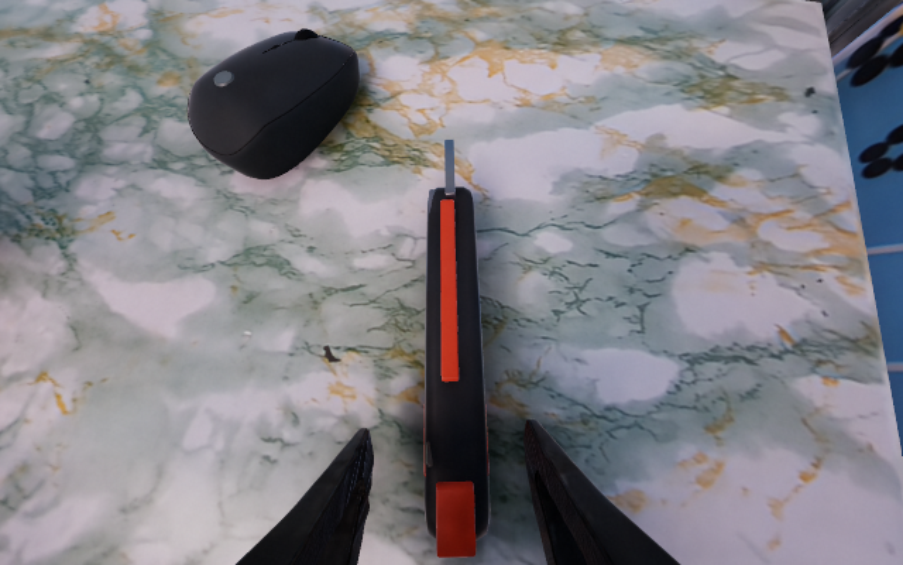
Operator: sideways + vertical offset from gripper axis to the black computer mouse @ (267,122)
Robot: To line the gripper up with the black computer mouse @ (267,122) in its own frame, it should move 82 mm to the left and 109 mm up.
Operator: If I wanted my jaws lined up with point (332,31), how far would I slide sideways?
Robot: Compared with the fingertips, point (332,31) sits off to the side by 77 mm to the left.
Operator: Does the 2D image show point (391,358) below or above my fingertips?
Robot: In the 2D image, point (391,358) is above the fingertips.
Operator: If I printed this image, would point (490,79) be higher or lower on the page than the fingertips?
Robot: In the image, point (490,79) appears higher than the fingertips.
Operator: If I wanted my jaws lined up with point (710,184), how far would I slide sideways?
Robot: Compared with the fingertips, point (710,184) sits off to the side by 139 mm to the right.
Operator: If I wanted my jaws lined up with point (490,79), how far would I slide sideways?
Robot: Compared with the fingertips, point (490,79) sits off to the side by 28 mm to the right.
